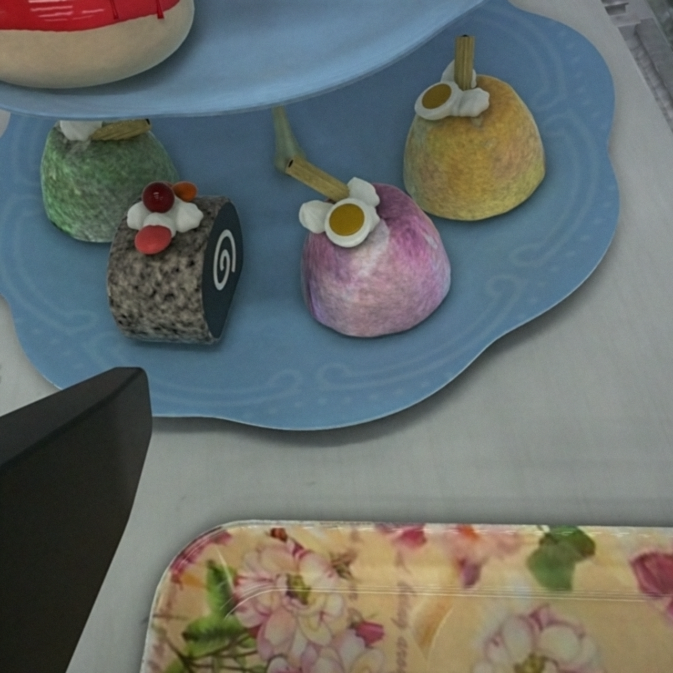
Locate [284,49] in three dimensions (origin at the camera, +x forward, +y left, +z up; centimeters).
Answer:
(21.9, 1.5, 8.1)

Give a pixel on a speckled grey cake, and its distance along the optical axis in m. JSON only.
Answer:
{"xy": [193, 293], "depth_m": 0.252}

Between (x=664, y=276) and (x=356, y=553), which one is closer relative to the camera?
(x=356, y=553)

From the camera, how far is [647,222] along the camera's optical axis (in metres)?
0.30

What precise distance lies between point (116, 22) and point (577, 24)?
0.25 metres

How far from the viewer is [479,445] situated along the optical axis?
10.06 inches

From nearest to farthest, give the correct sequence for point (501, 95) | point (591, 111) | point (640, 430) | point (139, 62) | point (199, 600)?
point (139, 62)
point (199, 600)
point (640, 430)
point (501, 95)
point (591, 111)

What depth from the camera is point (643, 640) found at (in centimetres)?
21.5

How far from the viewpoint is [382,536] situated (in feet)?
0.74

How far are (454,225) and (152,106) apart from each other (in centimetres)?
14.3

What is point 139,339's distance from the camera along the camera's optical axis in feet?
0.90

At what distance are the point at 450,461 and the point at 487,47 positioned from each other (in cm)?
19.7

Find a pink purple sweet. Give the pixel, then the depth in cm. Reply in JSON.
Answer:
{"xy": [391, 265], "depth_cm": 25.6}

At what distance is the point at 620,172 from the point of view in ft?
1.03

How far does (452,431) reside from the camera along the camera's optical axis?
0.26 meters

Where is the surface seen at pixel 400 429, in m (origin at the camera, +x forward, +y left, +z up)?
(0.262, -0.022, -0.031)

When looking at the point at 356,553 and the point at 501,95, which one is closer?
the point at 356,553

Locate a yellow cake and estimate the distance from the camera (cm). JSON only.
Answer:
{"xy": [460, 134], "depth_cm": 27.8}

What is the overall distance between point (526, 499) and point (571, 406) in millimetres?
37

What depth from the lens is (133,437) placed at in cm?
10.2
